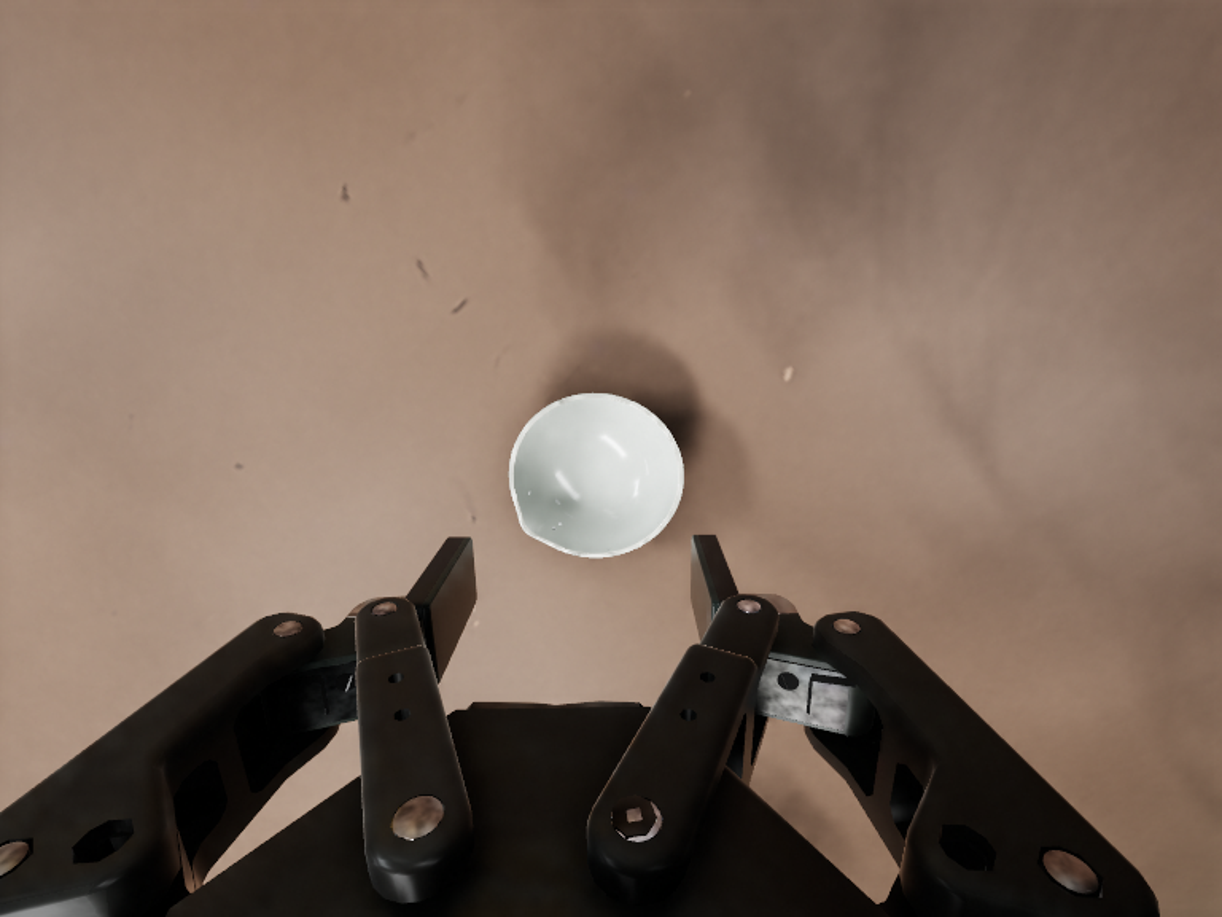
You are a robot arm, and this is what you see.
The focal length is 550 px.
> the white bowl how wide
6.7 cm
